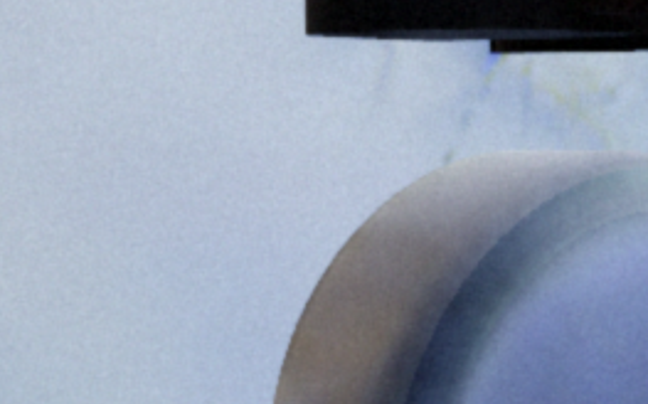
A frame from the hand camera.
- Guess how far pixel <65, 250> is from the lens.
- It's 19.7 centimeters away.
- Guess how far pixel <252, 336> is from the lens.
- It's 22.0 centimeters away.
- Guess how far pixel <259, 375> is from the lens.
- It's 22.1 centimeters away.
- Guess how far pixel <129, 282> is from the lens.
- It's 20.4 centimeters away.
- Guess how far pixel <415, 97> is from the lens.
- It's 23.9 centimeters away.
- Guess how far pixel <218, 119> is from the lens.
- It's 21.2 centimeters away.
